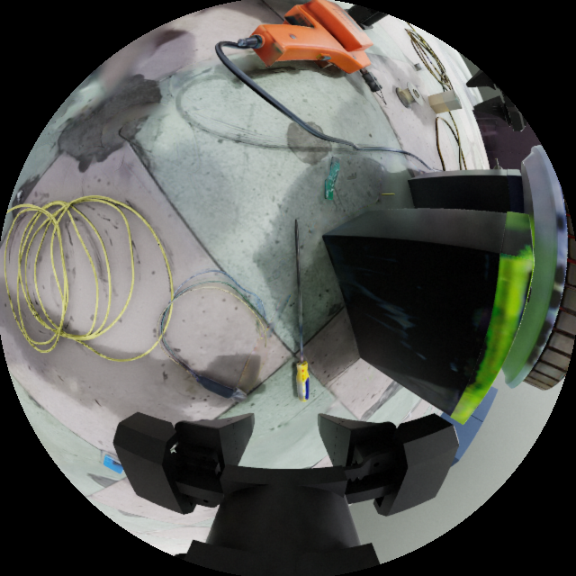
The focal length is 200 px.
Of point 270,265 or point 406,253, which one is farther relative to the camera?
point 270,265

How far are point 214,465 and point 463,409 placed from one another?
0.201m

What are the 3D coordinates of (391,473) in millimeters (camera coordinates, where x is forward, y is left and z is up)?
(63, -54, -97)

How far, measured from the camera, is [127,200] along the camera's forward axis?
105mm

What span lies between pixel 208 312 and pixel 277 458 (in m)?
0.284

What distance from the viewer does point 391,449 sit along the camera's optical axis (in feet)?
0.216

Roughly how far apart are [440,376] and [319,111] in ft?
0.920

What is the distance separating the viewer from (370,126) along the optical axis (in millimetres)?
182

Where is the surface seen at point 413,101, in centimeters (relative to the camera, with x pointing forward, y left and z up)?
(18.3, -21.1, 31.3)

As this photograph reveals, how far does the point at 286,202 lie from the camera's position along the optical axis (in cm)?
16.3

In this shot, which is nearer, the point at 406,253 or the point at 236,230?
the point at 406,253

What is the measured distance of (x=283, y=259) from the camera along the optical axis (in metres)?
0.174

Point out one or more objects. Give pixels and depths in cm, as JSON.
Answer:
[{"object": "orange soldering gun", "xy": [370, 81], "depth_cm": 13.9}, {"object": "green-topped black battery", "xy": [395, 283], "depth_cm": 13.3}]

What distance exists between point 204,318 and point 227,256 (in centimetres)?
5.3

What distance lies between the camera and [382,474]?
64 millimetres

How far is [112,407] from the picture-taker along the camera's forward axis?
124 mm

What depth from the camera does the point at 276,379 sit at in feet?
0.665

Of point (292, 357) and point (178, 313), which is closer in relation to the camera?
point (178, 313)
